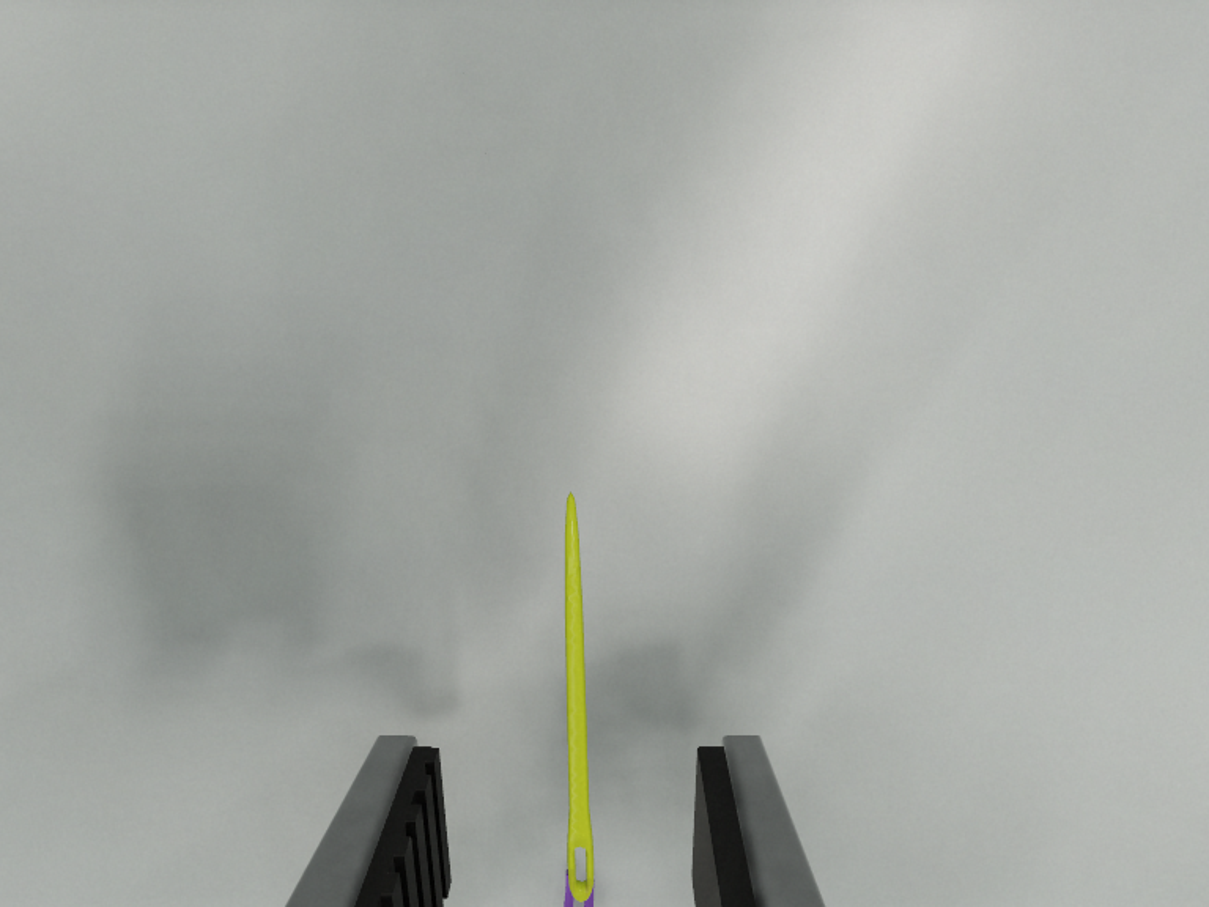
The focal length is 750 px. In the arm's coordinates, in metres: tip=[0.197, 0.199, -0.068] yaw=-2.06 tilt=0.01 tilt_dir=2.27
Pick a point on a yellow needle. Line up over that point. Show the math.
Yellow needle: pixel (581, 789)
Spot straight below the gripper: (579, 696)
Error right in the picture ≈ 0.000 m
Error up in the picture ≈ -0.017 m
Picture right, in the arm's axes = (cos(yaw), sin(yaw)) = (cos(-2.06), sin(-2.06)) = (-0.470, -0.883)
Picture up, in the arm's axes = (-sin(yaw), cos(yaw)) = (0.883, -0.470)
Move = error right * picture right + error up * picture up = 0.000 * (-0.470, -0.883) + (-0.017) * (0.883, -0.470) = (-0.015, 0.008) m
Goal = tip + move = (0.197, 0.199) + (-0.015, 0.008) = (0.182, 0.207) m
Distance to move = sqrt((-0.015)^2 + 0.008^2) = 0.017 m
Lined up already (within 0.02 m)? 0.017 < 0.02, so yes
